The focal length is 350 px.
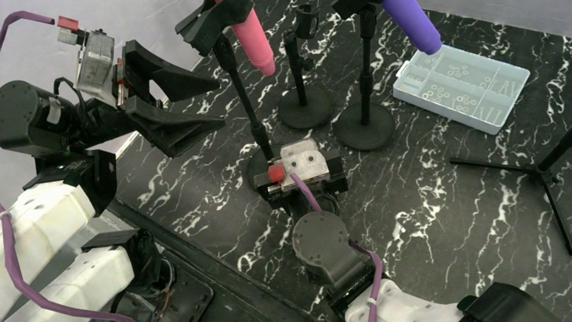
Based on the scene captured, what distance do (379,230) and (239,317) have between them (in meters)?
0.264

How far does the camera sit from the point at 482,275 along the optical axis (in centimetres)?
51.1

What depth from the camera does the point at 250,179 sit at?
2.129 feet

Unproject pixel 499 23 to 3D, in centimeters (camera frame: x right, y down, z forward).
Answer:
(45.7, -29.4, 74.3)

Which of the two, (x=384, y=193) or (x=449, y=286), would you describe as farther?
(x=384, y=193)

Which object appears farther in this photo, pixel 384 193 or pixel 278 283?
pixel 384 193

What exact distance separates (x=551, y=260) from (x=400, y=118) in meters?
0.325

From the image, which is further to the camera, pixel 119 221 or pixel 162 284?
pixel 119 221

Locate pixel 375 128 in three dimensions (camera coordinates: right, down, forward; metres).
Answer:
(0.167, -0.061, 0.649)

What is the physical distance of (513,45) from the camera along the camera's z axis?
0.708m

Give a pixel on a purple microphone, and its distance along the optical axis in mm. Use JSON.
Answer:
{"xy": [406, 14], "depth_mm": 415}

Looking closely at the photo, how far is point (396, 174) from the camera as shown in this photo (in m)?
0.614

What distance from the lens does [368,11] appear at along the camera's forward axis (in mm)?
440

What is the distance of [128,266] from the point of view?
0.466 meters

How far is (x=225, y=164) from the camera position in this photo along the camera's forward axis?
691mm

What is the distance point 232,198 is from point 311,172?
29.8cm

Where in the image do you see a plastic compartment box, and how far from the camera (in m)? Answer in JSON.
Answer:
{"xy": [489, 81], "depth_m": 0.642}

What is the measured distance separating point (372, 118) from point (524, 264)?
0.333 metres

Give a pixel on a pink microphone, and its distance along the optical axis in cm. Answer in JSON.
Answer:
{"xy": [253, 41], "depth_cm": 40.1}

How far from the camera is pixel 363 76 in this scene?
0.541 meters
